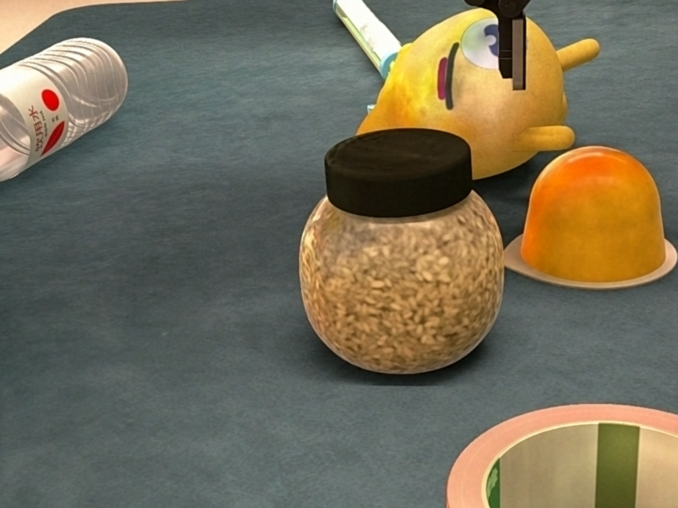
distance from the clear plastic water bottle located at [50, 83] to the point at [675, 249] is roughly 0.443 metres
Measured point to point, the point at [245, 211] and the point at [124, 325] are 0.156 metres apart.
From the lens, the point at [296, 158] is about 0.804 metres away.
Given the point at [442, 203] and the clear plastic water bottle located at [50, 83], the farther one from the lens is the clear plastic water bottle located at [50, 83].
Looking through the camera, the point at [245, 211] is about 0.718 metres away.
The camera's distance to the point at [571, 17] comes out to 1.147 metres.
Of the point at [253, 459] and the point at [124, 325], nearest the camera position is the point at [253, 459].
